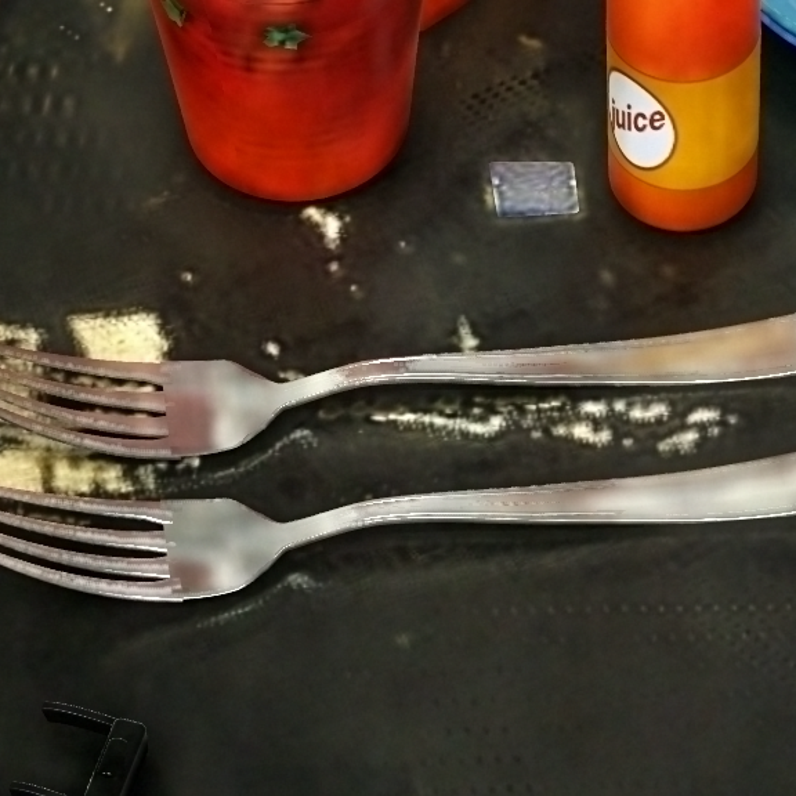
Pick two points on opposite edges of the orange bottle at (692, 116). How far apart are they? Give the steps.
Real size: about 3.2 cm
Edge pixels: (608, 116), (758, 116)
Size in the image = 758 - 608 = 150 px
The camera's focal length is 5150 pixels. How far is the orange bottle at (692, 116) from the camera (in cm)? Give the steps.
Distance = focal length * real size / size in the image = 5150 * 3.2 / 150 = 109.9 cm
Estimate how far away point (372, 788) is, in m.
1.036
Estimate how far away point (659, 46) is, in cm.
107.3
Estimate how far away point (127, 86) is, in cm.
115.1
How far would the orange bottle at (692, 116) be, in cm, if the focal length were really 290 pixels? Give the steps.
Distance = focal length * real size / size in the image = 290 * 3.2 / 150 = 6.2 cm
